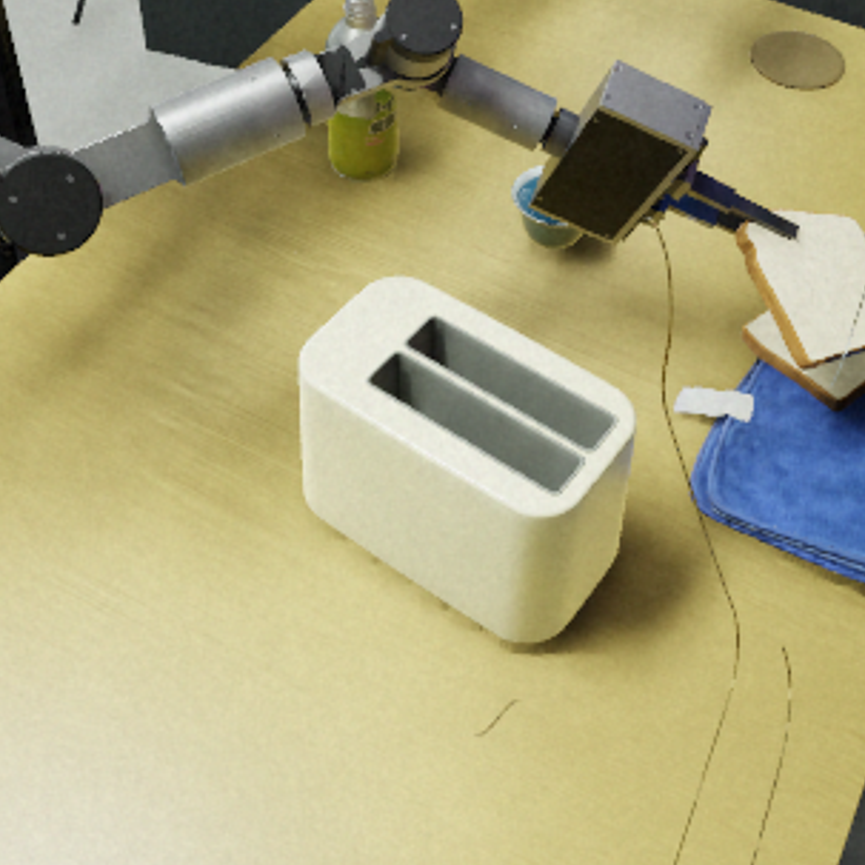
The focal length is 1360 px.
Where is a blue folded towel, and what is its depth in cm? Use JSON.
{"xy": [777, 483], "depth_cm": 103.3}
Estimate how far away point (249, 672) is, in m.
0.939
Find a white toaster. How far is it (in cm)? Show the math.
Location: (506, 532)
Edges: (299, 357), (616, 548)
Size in pixels = √((616 − 299)² + (548 − 357)²) = 370 px
Real size ≈ 25.8 cm
Distance from the camera = focal length × real size / size in pixels = 1360 × 25.8 / 370 = 94.8 cm
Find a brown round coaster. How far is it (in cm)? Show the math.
Location: (803, 52)
Edges: (751, 61), (844, 61)
Size in pixels = 844 − 751 = 93 px
Real size ≈ 10.1 cm
Distance from the camera = focal length × real size / size in pixels = 1360 × 10.1 / 93 = 147.7 cm
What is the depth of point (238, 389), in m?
1.116
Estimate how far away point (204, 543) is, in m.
1.011
